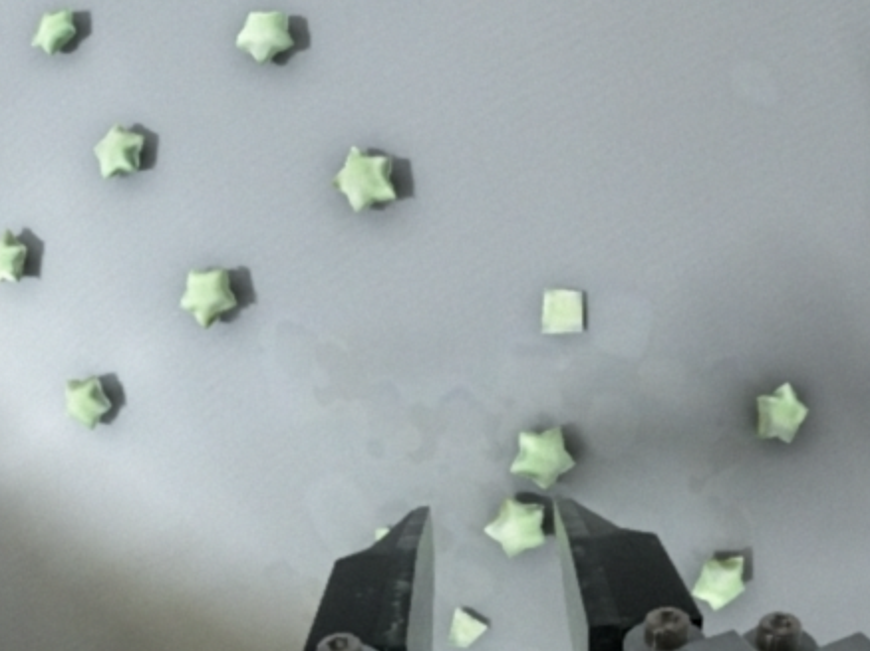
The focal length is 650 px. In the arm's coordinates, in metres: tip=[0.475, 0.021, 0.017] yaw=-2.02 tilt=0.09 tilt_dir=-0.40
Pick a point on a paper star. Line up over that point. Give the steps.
Paper star: pixel (372, 181)
Where the gripper would land: (488, 478)
Error right in the picture ≈ -0.021 m
Error up in the picture ≈ 0.076 m
Picture right, in the arm's axes = (cos(yaw), sin(yaw)) = (cos(-2.02), sin(-2.02)) = (-0.434, -0.901)
Picture up, in the arm's axes = (-sin(yaw), cos(yaw)) = (0.901, -0.434)
Move = error right × picture right + error up × picture up = -0.021 × (-0.434, -0.901) + 0.076 × (0.901, -0.434) = (0.078, -0.014) m
Target = tip + move = (0.475, 0.021) + (0.078, -0.014) = (0.553, 0.007) m
Distance to move = √(0.078² + (-0.014)²) = 0.079 m
Already lined up (within 0.02 m)? 0.079 ≥ 0.02, so no
